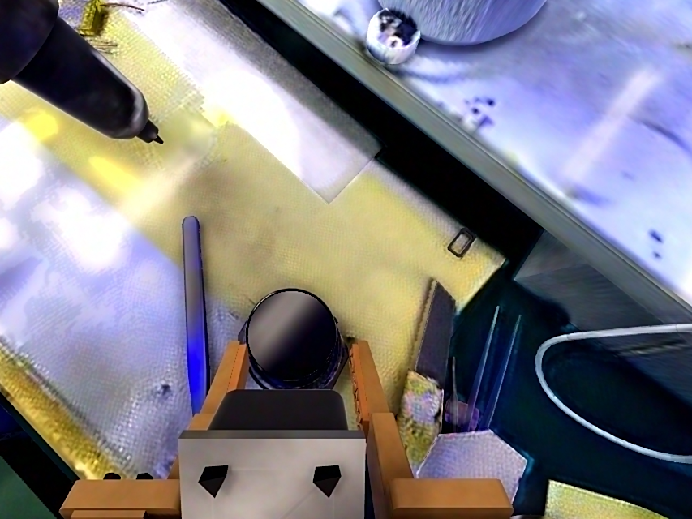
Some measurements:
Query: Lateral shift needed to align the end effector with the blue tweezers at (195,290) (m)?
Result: 0.056 to the left
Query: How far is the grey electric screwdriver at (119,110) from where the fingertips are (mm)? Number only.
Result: 126
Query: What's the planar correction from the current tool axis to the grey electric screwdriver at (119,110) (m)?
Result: 0.075 to the left / 0.088 up
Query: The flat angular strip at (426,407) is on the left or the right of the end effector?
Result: right
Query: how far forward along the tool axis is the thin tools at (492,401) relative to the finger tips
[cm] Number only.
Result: 1.0
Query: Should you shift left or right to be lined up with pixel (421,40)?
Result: right
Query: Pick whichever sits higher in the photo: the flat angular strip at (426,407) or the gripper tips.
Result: the gripper tips
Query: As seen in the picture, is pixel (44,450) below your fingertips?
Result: yes
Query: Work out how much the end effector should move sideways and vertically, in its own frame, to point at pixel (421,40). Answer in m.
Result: 0.048 to the right / 0.112 up
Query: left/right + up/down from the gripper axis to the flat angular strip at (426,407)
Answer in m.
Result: 0.062 to the right / 0.042 down
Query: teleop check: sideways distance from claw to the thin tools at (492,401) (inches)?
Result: 3.8 to the right
